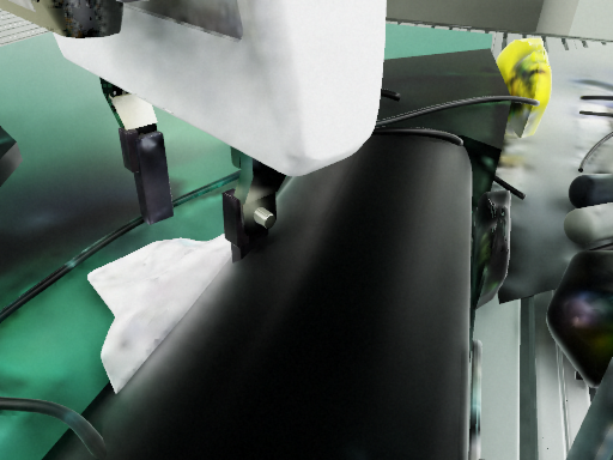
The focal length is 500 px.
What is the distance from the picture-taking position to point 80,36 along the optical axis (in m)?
0.149

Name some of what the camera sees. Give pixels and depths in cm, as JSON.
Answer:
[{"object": "scrap", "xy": [139, 298], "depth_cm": 24.3}]

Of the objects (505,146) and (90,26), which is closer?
(90,26)

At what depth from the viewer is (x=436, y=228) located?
0.239 meters

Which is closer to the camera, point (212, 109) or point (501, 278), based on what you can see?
point (212, 109)

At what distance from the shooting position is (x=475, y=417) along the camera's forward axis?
16.6cm

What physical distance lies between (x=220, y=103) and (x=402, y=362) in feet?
0.354

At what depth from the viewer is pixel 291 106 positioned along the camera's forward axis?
144 millimetres

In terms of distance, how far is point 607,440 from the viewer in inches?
3.25

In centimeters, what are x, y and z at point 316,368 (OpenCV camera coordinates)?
(0.3, 4.2, 15.3)

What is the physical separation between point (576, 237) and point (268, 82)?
23.5 centimetres

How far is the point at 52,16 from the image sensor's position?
0.485 feet

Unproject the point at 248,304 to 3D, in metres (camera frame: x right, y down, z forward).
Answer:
(-0.021, 0.027, 0.183)

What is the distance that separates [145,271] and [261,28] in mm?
176

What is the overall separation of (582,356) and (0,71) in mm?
645

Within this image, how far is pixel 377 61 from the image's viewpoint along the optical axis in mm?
160

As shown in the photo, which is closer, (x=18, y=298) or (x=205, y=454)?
(x=205, y=454)

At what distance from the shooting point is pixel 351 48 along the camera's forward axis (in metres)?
0.150
